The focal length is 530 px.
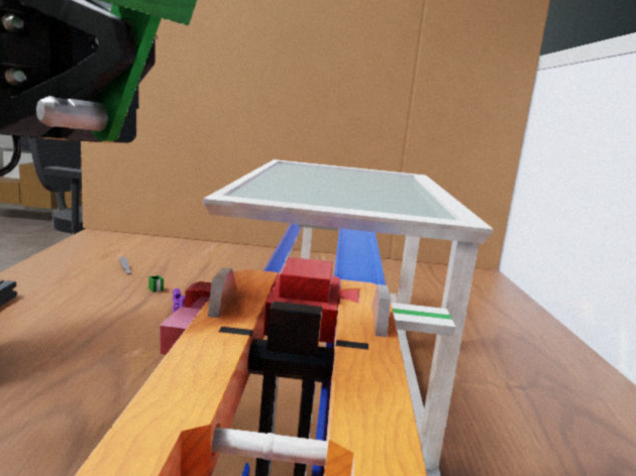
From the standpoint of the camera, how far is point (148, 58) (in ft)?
0.647

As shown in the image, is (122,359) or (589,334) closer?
(122,359)

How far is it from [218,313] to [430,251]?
2.727ft

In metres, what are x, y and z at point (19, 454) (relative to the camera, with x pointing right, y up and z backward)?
(-0.216, -0.157, -0.377)

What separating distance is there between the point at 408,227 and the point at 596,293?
482 mm

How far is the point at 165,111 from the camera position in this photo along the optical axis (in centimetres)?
96.8

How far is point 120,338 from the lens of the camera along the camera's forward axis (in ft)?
1.890

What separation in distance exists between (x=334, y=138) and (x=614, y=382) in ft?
1.948

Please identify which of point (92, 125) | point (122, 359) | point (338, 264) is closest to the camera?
point (92, 125)

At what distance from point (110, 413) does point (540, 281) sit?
67.1 centimetres

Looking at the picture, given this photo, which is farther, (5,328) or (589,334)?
(589,334)

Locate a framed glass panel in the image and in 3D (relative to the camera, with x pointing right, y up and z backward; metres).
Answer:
(399,199), at (0.064, 0.030, -0.419)

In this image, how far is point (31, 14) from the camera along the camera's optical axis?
221mm

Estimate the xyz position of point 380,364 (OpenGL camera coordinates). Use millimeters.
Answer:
(23, -47, -194)

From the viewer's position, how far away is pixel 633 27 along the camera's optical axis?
0.839 metres

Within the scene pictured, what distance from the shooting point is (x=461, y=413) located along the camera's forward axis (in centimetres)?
49.2

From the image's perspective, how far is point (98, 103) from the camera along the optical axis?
8.19 inches

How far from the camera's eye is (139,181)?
99.8cm
